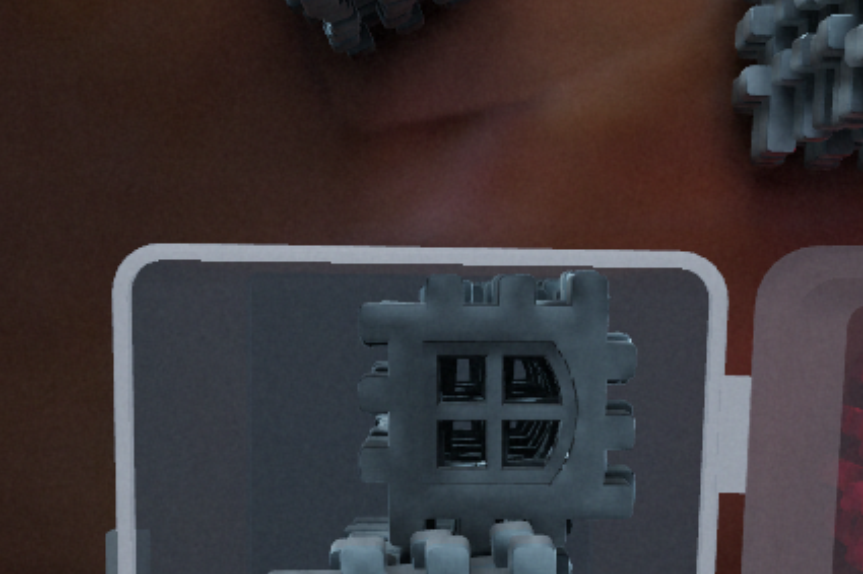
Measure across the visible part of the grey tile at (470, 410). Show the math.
Actual size ≈ 5.2 cm
Edge pixels: (361, 410), (625, 410)
Apparent size = 625 - 361 = 264 px
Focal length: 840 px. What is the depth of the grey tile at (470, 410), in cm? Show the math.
Depth = focal length · actual size / apparent size = 840 · 5.2 / 264 = 16.5 cm
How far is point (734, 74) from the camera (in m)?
0.216
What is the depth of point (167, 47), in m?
0.217
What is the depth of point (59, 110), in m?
0.219
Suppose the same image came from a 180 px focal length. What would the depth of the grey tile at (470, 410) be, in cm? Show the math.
Depth = focal length · actual size / apparent size = 180 · 5.2 / 264 = 3.5 cm
